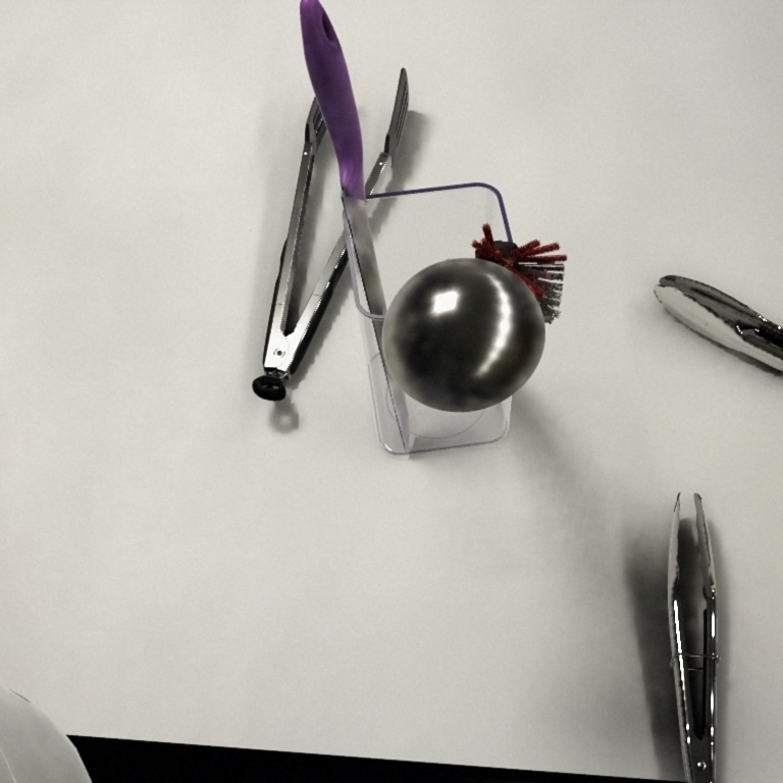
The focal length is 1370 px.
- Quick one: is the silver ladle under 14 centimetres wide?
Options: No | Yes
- Yes
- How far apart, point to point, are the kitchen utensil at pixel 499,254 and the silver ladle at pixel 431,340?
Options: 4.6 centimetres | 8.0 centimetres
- 8.0 centimetres
